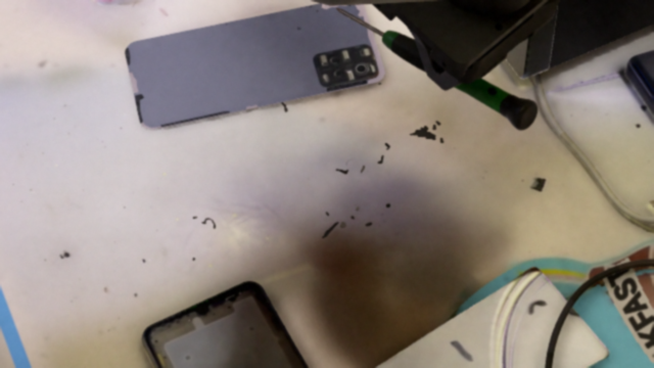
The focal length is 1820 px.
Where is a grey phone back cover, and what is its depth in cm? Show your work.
Position in the image: (257, 79)
Endpoints: (131, 87), (374, 37)
Size in the image = √((374 - 131)² + (87 - 37)²) = 248 px
Actual size ≈ 16.0 cm
Distance = focal length · actual size / size in the image = 1820 · 16.0 / 248 = 117.4 cm
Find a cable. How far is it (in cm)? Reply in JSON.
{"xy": [649, 219], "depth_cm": 108.4}
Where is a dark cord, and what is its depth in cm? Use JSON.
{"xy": [569, 304], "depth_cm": 106.1}
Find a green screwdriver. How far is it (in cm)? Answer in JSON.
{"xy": [520, 110], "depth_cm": 95.4}
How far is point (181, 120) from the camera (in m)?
1.148
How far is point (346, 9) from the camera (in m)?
1.193
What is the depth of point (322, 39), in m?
1.180
